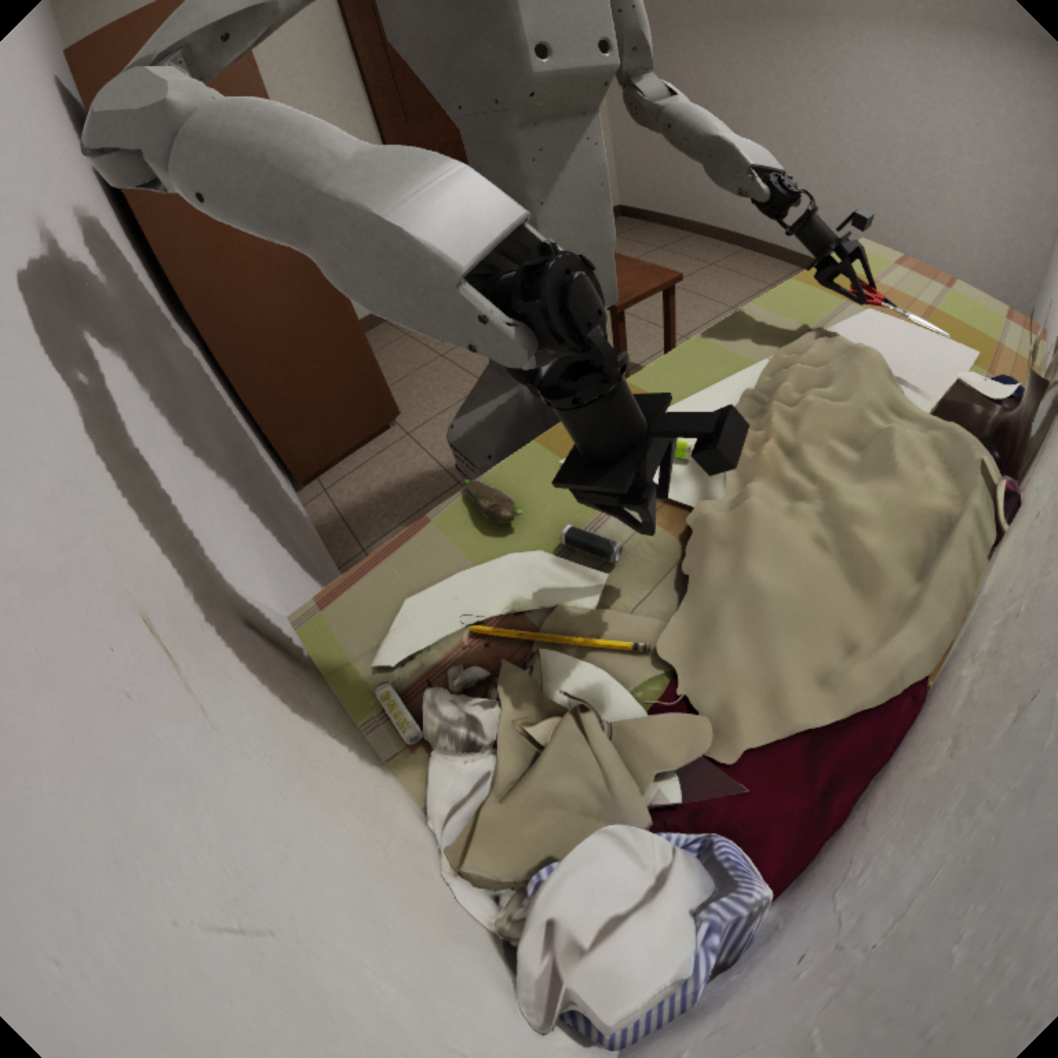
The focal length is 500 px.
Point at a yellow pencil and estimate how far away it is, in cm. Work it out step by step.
Position in the image: (624, 645)
Endpoints: (468, 629), (650, 648)
Size in pixels = sqrt((650 - 468)^2 + (648 - 629)^2) = 183 px
True size: about 17.8 cm
Depth = focal length * true size / size in pixels = 500 * 17.8 / 183 = 48.6 cm
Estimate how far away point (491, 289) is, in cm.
29.0
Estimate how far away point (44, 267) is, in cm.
30.9
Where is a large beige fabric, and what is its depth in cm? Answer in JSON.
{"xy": [807, 524], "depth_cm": 44.5}
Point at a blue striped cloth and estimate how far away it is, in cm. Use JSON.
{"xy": [726, 934], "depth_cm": 21.1}
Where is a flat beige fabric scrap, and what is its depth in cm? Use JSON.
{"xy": [615, 627], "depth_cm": 46.6}
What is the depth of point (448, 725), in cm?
40.2
